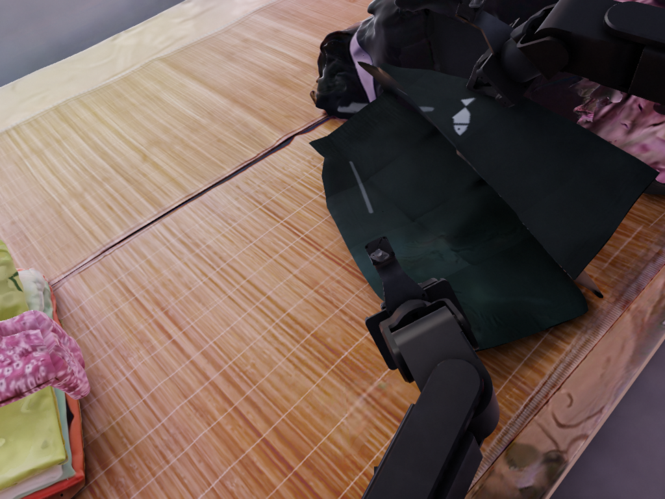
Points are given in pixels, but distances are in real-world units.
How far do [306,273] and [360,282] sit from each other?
8.8 centimetres

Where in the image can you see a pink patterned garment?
[33, 334]

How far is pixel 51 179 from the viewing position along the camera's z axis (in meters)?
1.06

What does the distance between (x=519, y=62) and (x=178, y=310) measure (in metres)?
0.59

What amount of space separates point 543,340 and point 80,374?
60.6cm

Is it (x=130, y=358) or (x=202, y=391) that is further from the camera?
(x=130, y=358)

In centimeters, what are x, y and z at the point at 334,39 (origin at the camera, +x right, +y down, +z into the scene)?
(0.4, -45.8, 111.5)

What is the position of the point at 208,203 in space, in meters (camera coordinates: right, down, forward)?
(-0.229, -0.084, 0.943)

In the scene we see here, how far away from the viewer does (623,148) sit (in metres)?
0.74

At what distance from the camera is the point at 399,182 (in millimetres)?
881

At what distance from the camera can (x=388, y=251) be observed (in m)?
0.54

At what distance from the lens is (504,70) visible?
64.0 centimetres

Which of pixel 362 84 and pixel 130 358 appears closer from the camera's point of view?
pixel 130 358

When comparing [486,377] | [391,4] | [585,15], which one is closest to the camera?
[486,377]

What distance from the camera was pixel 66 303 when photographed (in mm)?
823

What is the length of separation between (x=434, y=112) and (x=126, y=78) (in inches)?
35.73

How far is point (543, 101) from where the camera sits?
0.76m

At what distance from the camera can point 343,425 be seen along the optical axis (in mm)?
630
